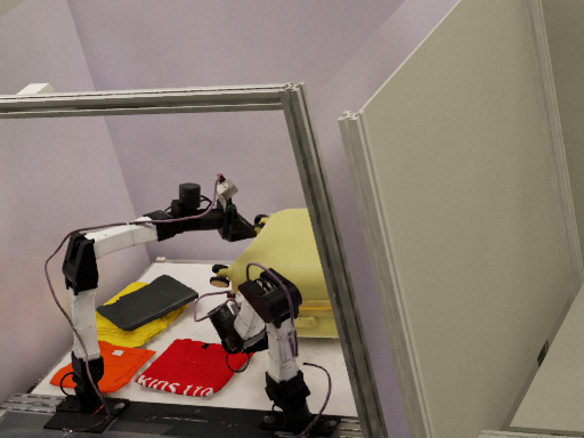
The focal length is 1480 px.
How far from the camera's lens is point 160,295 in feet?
14.04

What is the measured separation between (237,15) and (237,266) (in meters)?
0.69

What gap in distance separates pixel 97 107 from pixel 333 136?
1.598 ft

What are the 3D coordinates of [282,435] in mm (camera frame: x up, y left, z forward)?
(-521, 23, 3575)

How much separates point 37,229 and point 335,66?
952 mm

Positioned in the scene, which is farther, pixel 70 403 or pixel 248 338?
pixel 70 403

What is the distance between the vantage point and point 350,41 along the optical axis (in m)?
3.93

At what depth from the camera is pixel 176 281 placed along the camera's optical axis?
4.33 metres

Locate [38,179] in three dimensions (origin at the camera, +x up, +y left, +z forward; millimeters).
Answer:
(110, 709, 4143)

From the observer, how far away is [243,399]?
3.76 metres

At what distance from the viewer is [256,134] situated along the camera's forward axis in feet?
13.82

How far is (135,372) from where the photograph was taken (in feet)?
13.06

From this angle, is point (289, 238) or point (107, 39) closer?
point (289, 238)

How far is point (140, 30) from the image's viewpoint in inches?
165.07

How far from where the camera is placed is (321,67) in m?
4.01

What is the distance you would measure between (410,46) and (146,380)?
1.17m

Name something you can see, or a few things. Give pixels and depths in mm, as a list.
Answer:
- dark folded cloth (168, 288): 4318 mm

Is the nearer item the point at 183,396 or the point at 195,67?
the point at 183,396
